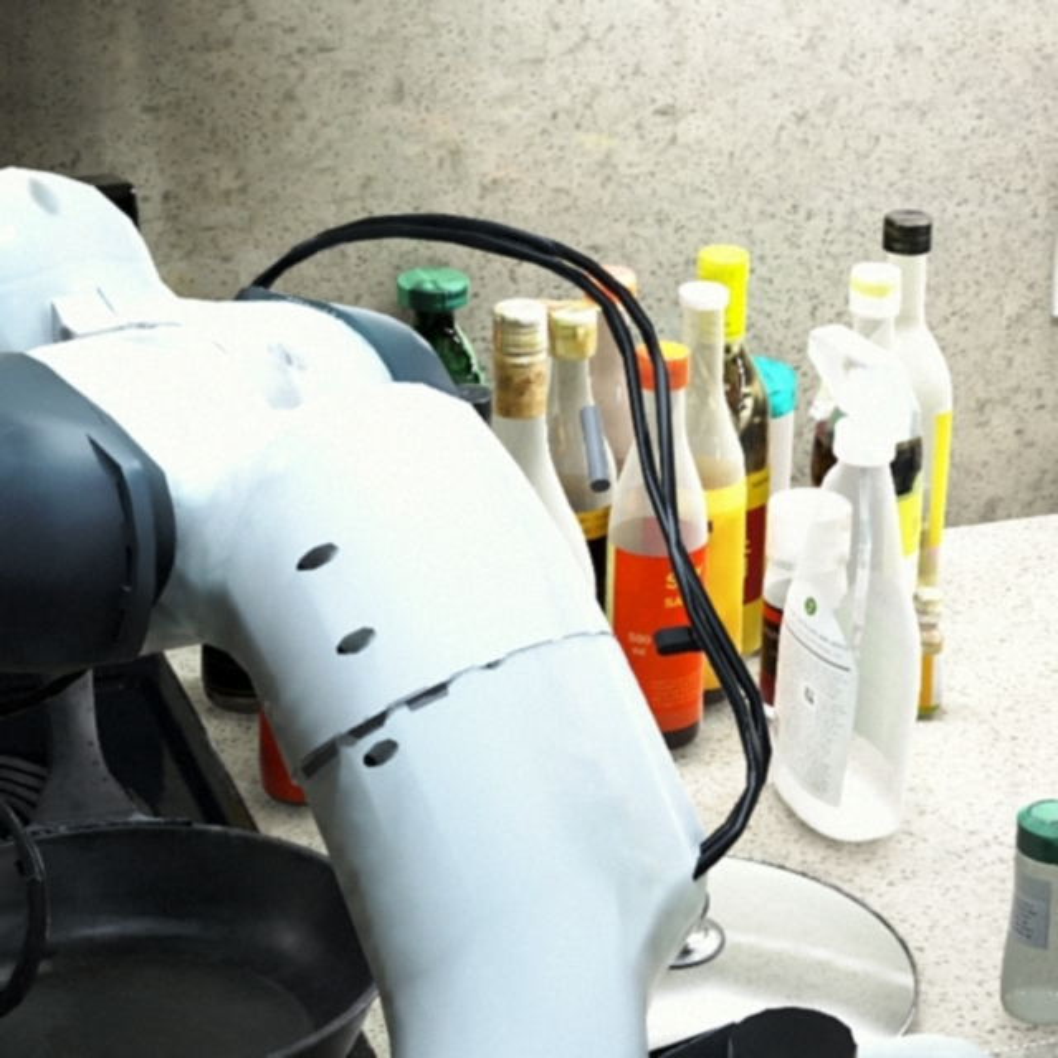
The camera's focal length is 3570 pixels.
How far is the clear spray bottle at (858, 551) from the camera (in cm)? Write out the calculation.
Physical size ~ 28.2 cm
Edges: (835, 838), (876, 347)
Apparent size = sqrt((876 - 835)**2 + (838 - 347)**2) = 493 px
Distance from the camera = focal length * physical size / apparent size = 3570 * 28.2 / 493 = 204.2 cm
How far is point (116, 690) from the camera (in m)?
2.08
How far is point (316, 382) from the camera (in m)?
1.19
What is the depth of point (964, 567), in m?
2.37
